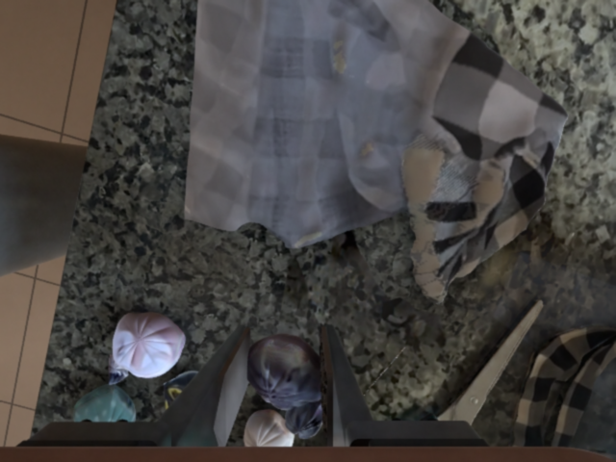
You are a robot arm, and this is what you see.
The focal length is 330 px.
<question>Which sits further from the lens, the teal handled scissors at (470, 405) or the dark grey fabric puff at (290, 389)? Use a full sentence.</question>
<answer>Of the dark grey fabric puff at (290, 389) and the teal handled scissors at (470, 405), the one with the larger depth is the teal handled scissors.</answer>
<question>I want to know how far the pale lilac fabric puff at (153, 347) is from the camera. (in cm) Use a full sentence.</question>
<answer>The range from the camera to the pale lilac fabric puff at (153, 347) is 18.9 cm.</answer>
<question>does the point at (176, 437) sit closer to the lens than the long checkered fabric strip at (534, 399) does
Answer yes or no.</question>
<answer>yes</answer>
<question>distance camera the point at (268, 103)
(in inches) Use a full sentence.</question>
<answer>From the viewpoint of this photo, the point at (268, 103) is 7.4 in away.</answer>
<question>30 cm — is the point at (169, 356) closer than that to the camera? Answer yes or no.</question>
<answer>yes</answer>
